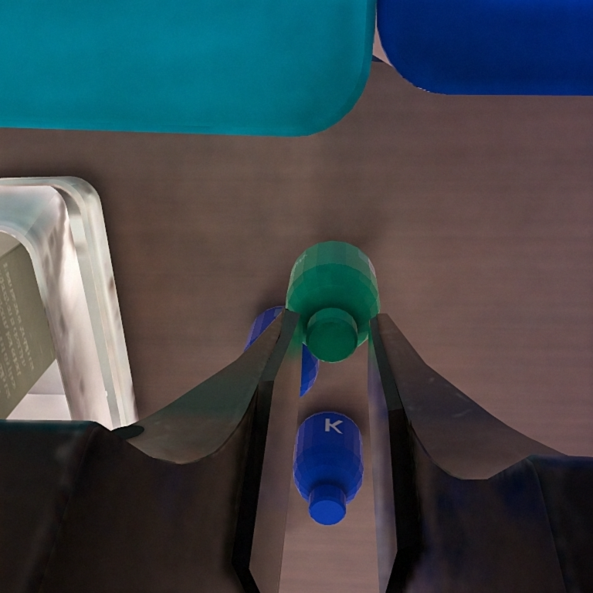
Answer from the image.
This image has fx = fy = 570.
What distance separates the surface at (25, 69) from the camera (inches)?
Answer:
2.6 in
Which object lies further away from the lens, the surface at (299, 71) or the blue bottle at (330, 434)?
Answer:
the blue bottle at (330, 434)
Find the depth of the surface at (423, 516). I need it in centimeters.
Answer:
7.0 cm
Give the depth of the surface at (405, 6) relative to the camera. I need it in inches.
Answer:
2.4 in
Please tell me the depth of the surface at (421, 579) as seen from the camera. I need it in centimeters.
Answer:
7.4 cm
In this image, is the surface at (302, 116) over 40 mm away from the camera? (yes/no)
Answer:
yes
